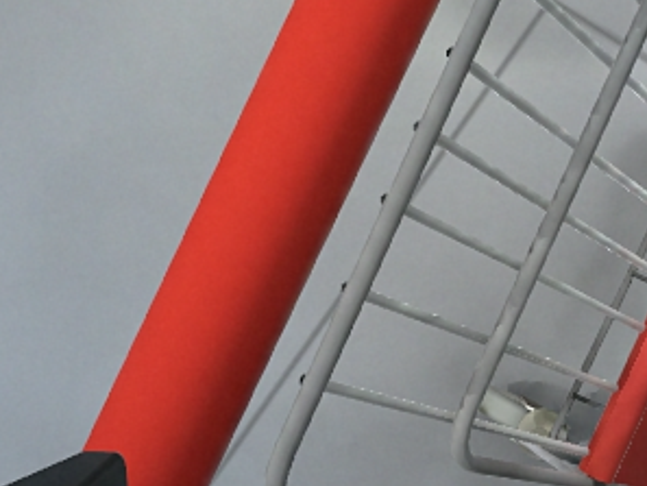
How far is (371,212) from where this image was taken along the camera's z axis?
119.4cm

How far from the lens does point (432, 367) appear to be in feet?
3.782

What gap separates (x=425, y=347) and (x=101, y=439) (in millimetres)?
973

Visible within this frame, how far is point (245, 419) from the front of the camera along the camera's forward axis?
1213mm

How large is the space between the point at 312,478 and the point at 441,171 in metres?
0.381

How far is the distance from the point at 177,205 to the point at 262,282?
1.085 meters

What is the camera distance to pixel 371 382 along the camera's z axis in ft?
3.845

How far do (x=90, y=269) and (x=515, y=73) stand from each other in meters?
0.562

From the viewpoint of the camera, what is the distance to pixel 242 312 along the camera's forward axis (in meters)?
0.196

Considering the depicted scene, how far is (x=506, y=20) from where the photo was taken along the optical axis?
3.840 ft

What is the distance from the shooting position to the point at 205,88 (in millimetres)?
1273

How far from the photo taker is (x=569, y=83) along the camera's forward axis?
114.1cm

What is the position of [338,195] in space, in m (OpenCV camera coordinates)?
(0.003, -0.009, 0.201)

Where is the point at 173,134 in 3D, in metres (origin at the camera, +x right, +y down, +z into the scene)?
(-0.179, -0.131, 1.279)

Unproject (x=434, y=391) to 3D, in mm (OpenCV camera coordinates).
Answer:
(125, 167, 1149)

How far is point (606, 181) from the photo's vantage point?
1.116m
